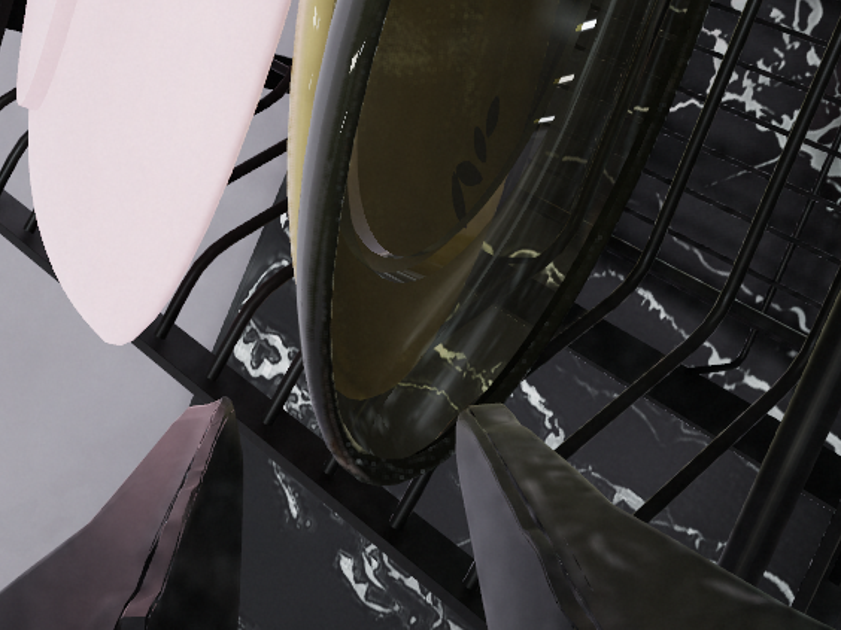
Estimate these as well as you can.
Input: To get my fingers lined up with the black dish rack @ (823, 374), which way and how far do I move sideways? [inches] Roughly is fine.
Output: It comes to 2 inches right.
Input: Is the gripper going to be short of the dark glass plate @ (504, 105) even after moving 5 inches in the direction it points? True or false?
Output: false
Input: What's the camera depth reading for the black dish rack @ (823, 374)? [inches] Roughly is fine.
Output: Maybe 6 inches.
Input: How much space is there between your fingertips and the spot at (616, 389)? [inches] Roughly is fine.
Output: My estimate: 15 inches.
